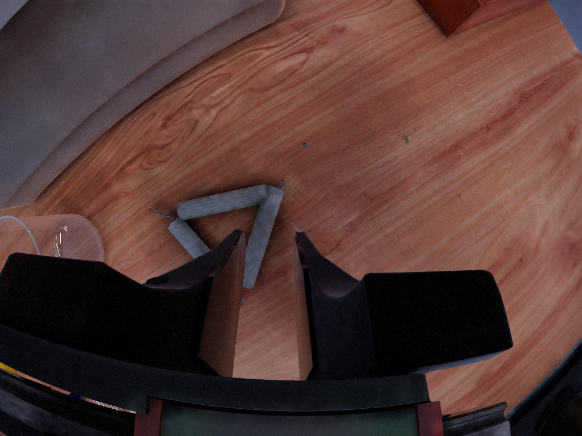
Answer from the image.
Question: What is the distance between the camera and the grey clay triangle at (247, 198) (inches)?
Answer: The grey clay triangle at (247, 198) sits about 6.7in away.

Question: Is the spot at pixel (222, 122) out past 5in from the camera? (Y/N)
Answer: Y.

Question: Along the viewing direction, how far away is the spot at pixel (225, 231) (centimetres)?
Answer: It's 18.1cm away.

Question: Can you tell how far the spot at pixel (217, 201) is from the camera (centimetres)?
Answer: It's about 16.9cm away.

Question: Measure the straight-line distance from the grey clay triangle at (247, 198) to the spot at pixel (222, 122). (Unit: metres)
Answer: Around 0.052m, point to point.

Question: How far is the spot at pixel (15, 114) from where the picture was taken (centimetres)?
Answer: The spot at pixel (15, 114) sits about 8.2cm away.

